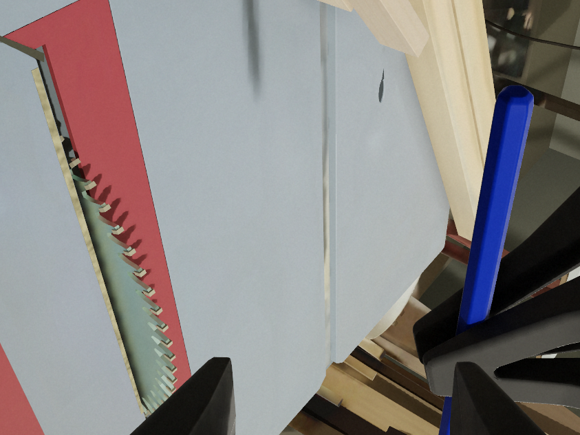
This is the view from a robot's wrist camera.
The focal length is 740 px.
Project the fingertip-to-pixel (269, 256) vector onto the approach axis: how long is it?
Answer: about 268 mm
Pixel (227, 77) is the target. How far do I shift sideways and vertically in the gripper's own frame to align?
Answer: 53 mm to the left and 26 mm down
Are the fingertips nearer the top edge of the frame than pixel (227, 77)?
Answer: no
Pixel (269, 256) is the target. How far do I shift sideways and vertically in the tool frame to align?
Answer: 42 mm to the left and 148 mm down
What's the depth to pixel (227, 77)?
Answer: about 326 mm
